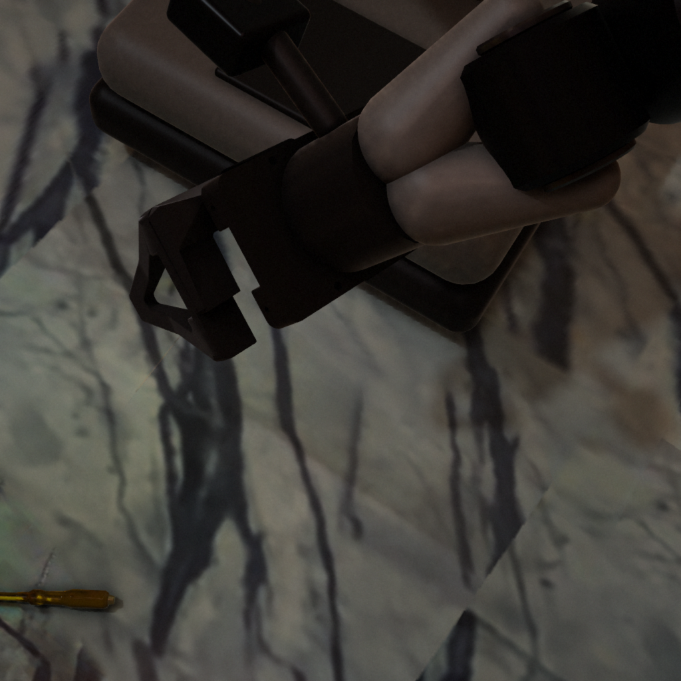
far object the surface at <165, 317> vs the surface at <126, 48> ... The surface at <126, 48>
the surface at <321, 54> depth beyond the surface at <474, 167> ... 28 inches
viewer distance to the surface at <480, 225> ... 16 inches
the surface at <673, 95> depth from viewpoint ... 15 inches
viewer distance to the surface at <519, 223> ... 16 inches
